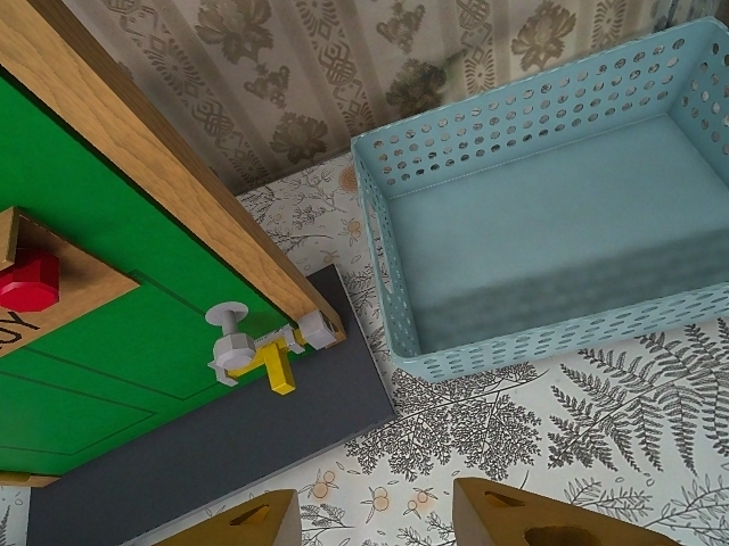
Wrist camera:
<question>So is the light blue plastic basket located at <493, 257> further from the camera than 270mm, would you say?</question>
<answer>Yes.</answer>
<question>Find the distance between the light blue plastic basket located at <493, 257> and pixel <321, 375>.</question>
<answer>176mm.</answer>
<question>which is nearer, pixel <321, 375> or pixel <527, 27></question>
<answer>Pixel <321, 375>.</answer>
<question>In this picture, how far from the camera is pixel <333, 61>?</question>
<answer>417mm.</answer>
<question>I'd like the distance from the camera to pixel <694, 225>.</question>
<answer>324mm.</answer>
